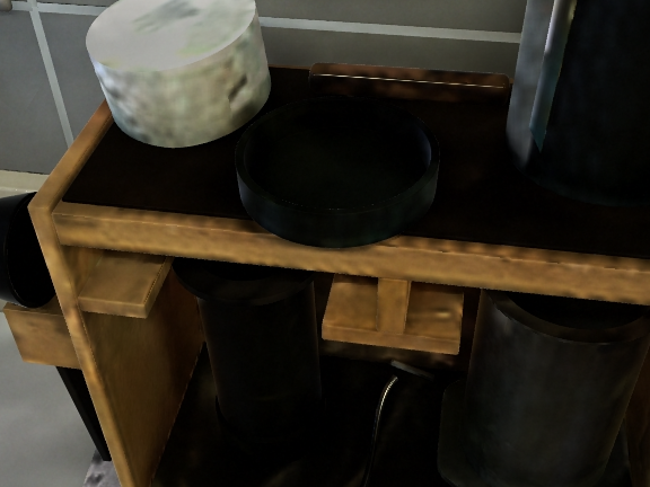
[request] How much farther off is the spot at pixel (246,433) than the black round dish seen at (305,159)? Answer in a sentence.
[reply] The range offset of the spot at pixel (246,433) beyond the black round dish seen at (305,159) is 11.2 centimetres.
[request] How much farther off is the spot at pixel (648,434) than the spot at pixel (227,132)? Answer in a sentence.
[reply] The range offset of the spot at pixel (648,434) beyond the spot at pixel (227,132) is 8.2 centimetres.
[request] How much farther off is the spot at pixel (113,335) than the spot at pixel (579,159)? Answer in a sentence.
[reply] The range offset of the spot at pixel (113,335) beyond the spot at pixel (579,159) is 8.2 centimetres.
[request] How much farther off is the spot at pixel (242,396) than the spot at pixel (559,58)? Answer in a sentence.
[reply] The range offset of the spot at pixel (242,396) beyond the spot at pixel (559,58) is 13.3 centimetres.
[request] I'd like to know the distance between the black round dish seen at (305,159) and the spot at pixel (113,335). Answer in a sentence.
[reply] A straight line from the black round dish seen at (305,159) to the spot at pixel (113,335) would be 12.2 centimetres long.
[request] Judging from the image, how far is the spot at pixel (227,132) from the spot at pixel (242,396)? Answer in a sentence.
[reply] The estimated distance from the spot at pixel (242,396) to the spot at pixel (227,132) is 13.8 centimetres.
